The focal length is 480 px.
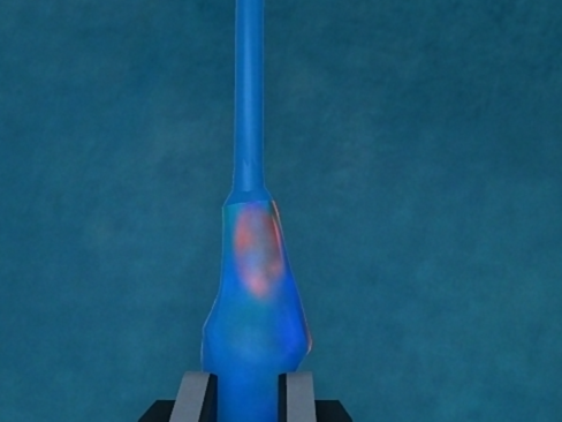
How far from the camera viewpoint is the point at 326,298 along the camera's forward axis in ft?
0.60

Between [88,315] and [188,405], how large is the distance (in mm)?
113

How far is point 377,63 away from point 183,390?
0.15m

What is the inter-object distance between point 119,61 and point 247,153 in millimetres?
118

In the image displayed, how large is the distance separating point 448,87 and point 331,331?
0.11 metres

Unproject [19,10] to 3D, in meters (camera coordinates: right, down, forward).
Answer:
(-0.104, -0.079, 0.197)

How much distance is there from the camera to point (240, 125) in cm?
10.3

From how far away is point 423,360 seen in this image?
0.592ft

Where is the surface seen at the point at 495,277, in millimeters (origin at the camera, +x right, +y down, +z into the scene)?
(82, 25, 183)

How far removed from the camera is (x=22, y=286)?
186mm

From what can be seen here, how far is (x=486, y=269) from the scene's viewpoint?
0.602 feet

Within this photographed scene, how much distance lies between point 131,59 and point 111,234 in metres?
0.07

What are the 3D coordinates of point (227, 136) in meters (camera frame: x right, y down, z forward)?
(-0.021, -0.029, 0.190)

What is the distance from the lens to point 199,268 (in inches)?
7.30

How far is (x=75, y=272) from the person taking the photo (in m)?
0.19

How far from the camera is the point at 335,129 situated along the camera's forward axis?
0.19 meters

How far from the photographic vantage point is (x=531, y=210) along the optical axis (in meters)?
0.19

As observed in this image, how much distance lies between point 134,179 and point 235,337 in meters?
0.11
